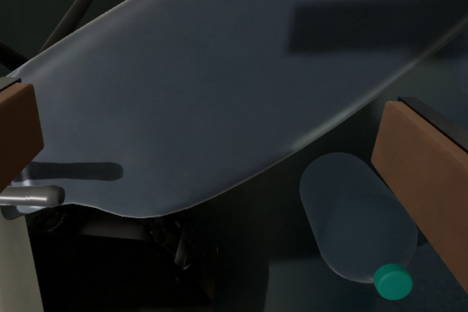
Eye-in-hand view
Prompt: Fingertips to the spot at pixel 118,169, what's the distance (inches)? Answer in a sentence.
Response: The gap between the jaw tips and the spot at pixel 118,169 is about 4.1 in.

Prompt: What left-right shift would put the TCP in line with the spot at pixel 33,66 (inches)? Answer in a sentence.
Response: The side-to-side move that centers the gripper on the spot at pixel 33,66 is 3.1 in to the left.

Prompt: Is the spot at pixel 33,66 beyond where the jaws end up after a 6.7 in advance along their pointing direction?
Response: No

